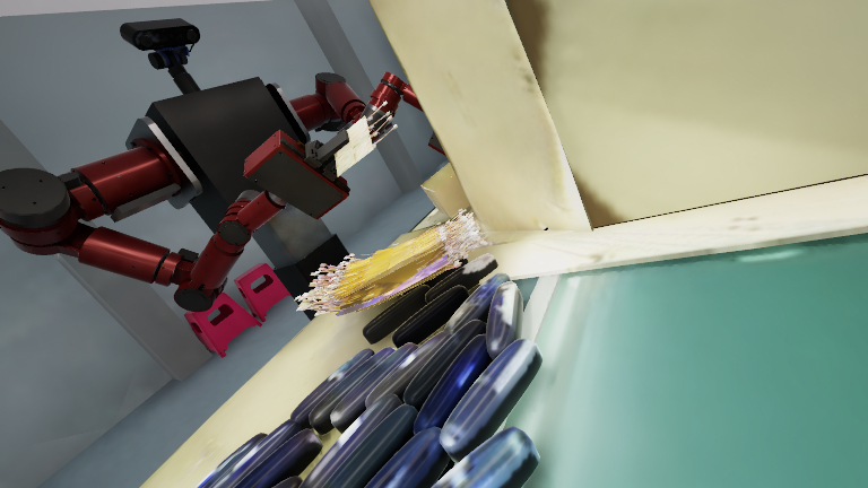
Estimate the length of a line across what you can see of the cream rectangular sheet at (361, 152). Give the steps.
True size ≈ 11.9 cm
Opposite edges: (336, 172), (397, 125)
Apparent size = √((397 − 336)² + (172 − 125)²) = 77 px
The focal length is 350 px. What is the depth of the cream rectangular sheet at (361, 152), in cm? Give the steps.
Distance = focal length × true size ÷ apparent size = 350 × 11.9 ÷ 77 = 54.1 cm
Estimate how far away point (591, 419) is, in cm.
23.3
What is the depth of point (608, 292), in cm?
33.2
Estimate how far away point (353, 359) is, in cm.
39.1
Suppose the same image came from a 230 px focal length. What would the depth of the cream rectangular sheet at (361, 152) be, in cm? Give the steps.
Distance = focal length × true size ÷ apparent size = 230 × 11.9 ÷ 77 = 35.5 cm
